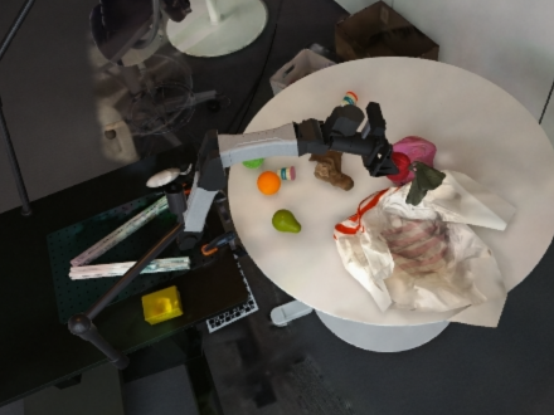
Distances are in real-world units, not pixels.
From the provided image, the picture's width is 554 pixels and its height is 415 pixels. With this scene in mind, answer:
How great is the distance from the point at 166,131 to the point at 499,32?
1540mm

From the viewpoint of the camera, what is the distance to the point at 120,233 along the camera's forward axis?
1.649m

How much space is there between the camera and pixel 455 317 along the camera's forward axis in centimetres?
141.7

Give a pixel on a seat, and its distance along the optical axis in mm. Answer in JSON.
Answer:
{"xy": [111, 45], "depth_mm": 2405}

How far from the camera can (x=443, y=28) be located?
8.591ft

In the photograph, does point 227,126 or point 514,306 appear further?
point 227,126

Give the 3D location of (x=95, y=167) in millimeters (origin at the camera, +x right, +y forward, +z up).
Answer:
(-913, 2926, 199)

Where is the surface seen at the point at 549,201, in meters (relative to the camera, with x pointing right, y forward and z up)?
(0.792, 1.596, 0.017)

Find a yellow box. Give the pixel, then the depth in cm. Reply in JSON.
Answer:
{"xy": [156, 307], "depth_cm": 149.1}

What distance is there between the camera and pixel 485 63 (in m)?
2.489

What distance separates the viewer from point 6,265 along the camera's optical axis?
5.571 feet

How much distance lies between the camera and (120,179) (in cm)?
180.7

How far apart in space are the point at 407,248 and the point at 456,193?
0.673 ft

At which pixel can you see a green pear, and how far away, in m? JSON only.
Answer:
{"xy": [288, 225], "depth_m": 1.617}

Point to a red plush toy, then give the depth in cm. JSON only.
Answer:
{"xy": [435, 179], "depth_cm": 137.6}

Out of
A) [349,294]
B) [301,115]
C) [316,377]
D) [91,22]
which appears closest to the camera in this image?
[349,294]

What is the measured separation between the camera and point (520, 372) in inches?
81.89

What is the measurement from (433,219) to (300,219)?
1.274 ft

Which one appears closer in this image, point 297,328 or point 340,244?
point 340,244

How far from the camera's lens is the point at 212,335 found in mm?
2344

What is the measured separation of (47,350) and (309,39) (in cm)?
230.9
